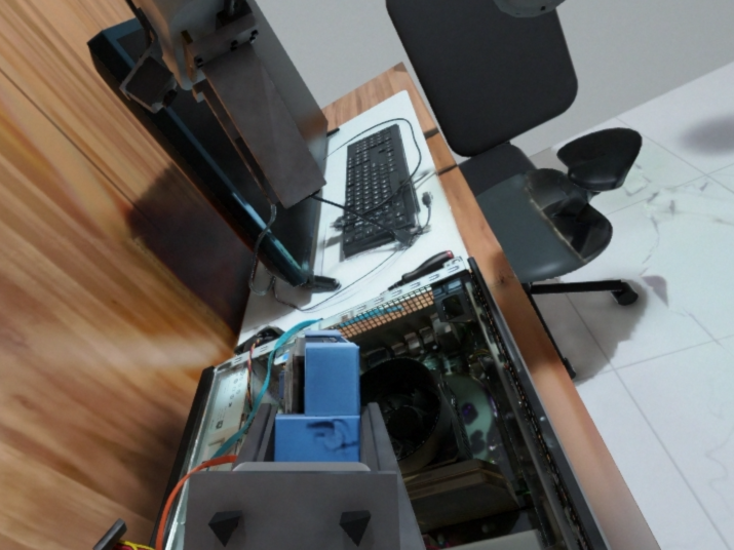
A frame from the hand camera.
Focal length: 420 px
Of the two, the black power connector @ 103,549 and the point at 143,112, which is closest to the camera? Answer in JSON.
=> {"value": "black power connector @ 103,549"}
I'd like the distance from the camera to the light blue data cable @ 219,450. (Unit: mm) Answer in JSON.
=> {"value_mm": 426}
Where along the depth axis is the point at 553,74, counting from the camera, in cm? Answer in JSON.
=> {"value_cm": 124.0}
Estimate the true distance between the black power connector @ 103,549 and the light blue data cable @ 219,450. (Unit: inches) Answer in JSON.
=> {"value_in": 5.1}
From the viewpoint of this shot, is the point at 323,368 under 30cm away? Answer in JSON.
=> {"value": true}
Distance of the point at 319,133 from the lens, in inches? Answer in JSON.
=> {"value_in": 42.3}
